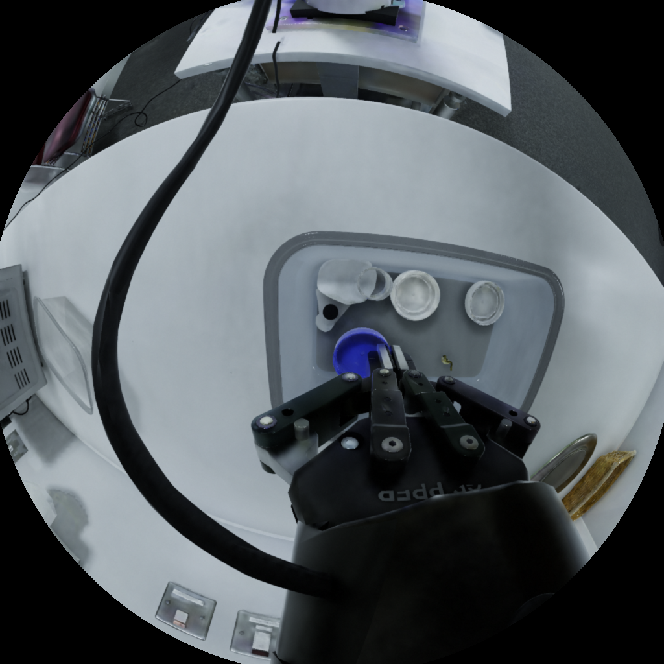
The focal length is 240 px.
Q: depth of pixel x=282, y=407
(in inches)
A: 3.5 inches
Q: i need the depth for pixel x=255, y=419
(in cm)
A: 8.0 centimeters
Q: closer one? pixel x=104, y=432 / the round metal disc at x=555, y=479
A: the round metal disc at x=555, y=479
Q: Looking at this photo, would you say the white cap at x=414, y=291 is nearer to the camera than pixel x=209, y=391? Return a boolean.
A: true
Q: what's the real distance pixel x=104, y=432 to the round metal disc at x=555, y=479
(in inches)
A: 32.2 inches
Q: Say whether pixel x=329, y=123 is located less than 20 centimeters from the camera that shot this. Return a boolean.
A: true
